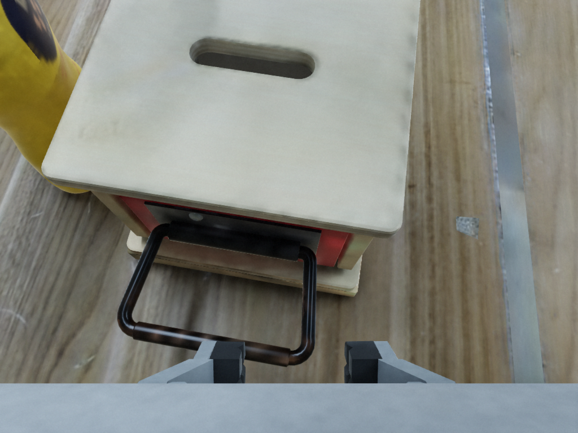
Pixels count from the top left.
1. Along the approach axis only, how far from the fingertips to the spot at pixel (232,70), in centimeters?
5.5 cm
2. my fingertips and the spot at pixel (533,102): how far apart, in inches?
12.0 in
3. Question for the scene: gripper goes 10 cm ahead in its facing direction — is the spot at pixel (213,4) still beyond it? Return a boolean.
False
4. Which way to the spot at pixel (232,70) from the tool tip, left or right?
Left
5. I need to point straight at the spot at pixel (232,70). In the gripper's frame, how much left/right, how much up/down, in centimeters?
Left by 2.8 cm and up by 11.3 cm
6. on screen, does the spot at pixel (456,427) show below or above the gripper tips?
Below
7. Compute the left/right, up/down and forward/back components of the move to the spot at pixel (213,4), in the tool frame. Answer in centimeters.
Left by 3.9 cm, up by 14.8 cm and forward by 7.2 cm
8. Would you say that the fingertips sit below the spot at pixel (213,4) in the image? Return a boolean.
True
